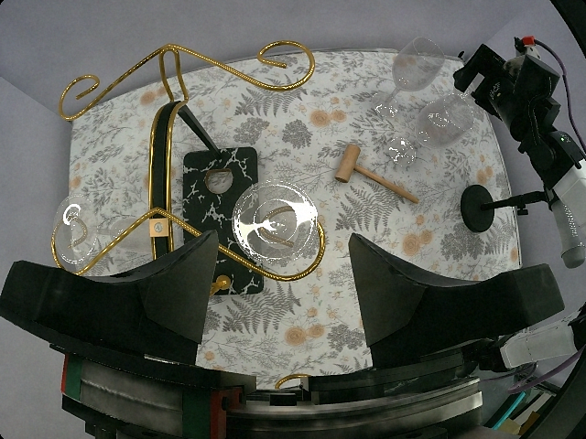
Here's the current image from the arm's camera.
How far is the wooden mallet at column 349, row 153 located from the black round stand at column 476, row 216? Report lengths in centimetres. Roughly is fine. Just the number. 34
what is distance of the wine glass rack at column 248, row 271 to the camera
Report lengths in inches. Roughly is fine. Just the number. 17
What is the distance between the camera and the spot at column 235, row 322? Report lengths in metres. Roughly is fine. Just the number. 0.43
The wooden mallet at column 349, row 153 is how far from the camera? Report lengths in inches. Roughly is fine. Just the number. 18
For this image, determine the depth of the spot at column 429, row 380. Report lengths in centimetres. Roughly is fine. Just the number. 45
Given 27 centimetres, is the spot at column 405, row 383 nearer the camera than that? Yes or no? No.
